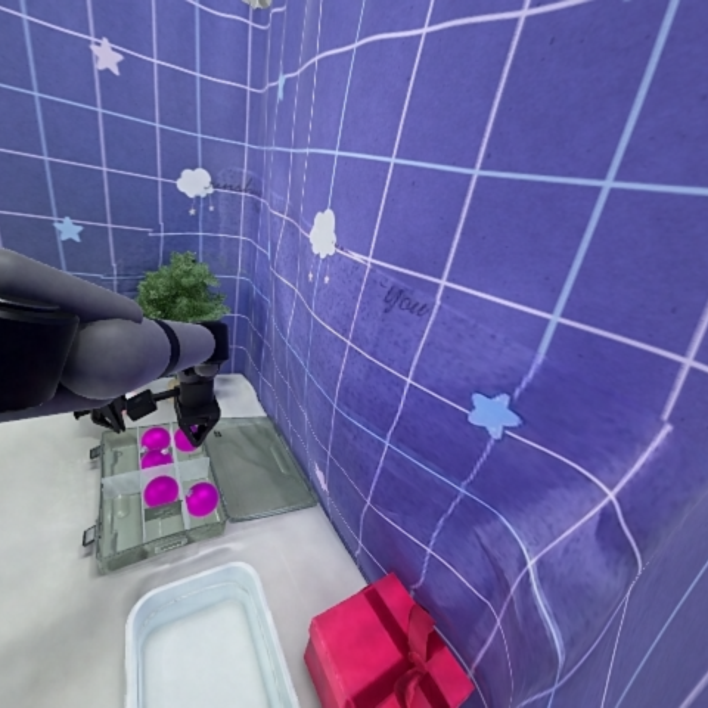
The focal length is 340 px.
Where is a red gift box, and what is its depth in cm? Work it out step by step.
Pixel: (413, 665)
Opposite edges: (333, 693), (436, 632)
Span in pixels = sqrt((436 - 333)**2 + (693 - 632)**2) = 120 px
True span ~ 14.4 cm
Distance = focal length * true span / span in pixels = 340 * 14.4 / 120 = 40.8 cm
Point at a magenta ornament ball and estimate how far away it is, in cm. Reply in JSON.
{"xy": [199, 505], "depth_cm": 58.2}
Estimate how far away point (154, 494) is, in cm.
58.6
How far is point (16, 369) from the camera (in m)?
0.196
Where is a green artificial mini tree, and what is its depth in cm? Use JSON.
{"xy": [164, 294], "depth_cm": 74.4}
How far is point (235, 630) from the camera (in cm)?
46.9
